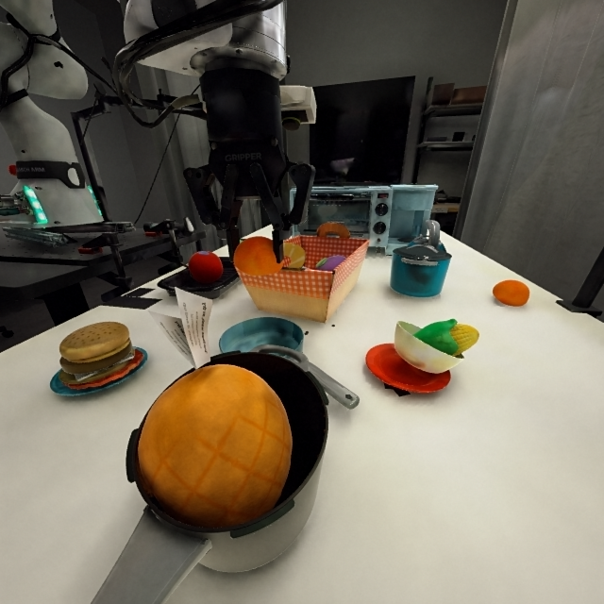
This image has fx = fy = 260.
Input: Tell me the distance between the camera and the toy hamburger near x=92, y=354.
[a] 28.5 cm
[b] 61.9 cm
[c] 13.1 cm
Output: a
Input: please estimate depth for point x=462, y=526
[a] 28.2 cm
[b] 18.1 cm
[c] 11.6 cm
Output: b
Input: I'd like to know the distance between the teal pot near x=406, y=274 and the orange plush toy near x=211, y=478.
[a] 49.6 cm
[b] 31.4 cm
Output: a
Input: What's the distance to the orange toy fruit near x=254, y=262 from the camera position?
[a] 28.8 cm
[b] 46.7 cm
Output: a
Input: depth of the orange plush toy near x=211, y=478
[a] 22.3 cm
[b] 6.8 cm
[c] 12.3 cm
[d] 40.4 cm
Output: c
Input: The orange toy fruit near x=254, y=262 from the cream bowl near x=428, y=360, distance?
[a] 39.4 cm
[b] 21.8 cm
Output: b
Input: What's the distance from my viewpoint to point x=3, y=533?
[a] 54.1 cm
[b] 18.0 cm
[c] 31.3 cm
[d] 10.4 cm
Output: b
